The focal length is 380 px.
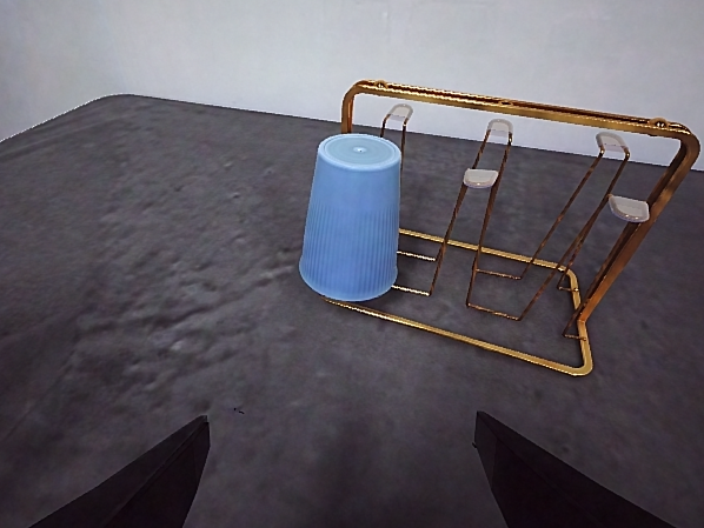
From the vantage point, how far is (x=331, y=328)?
0.333 metres

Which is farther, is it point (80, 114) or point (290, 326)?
point (80, 114)

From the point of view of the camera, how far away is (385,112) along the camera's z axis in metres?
0.628

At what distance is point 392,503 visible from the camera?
0.788 ft

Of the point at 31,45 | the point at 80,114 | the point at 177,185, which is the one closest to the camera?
the point at 177,185

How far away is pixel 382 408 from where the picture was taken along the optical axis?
0.930 feet

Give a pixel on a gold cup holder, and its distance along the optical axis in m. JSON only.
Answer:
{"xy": [633, 214], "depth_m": 0.225}

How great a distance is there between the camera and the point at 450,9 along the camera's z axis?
0.517 m

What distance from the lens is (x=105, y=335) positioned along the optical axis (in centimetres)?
31.2

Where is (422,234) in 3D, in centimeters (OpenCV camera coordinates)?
(7.6, -3.4, 42.9)

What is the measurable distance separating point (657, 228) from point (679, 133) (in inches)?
10.81

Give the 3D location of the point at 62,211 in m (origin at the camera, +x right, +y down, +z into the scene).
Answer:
(-0.351, -0.064, 0.435)

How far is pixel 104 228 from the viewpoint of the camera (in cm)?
41.5

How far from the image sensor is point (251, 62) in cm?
62.7

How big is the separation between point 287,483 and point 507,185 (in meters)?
0.448

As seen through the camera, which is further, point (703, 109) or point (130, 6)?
point (130, 6)

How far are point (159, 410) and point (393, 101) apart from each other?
54.6 cm

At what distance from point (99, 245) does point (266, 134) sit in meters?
0.319
